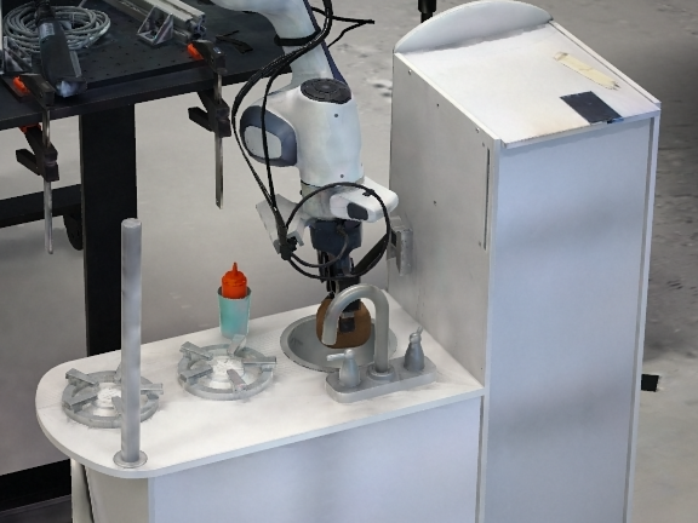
the faucet at (382, 305) camera range = 14 ft.
the grey burner grate at (228, 379) / the white curved panel at (481, 12) distance = 2 ft.
the white curved panel at (481, 12) camera distance = 14 ft.
pixel (228, 429) to the faucet at (382, 305) straight line = 1 ft.
estimated depth of pixel (102, 220) = 15 ft.
the teal container at (238, 320) / pixel (473, 345) distance = 1 ft.
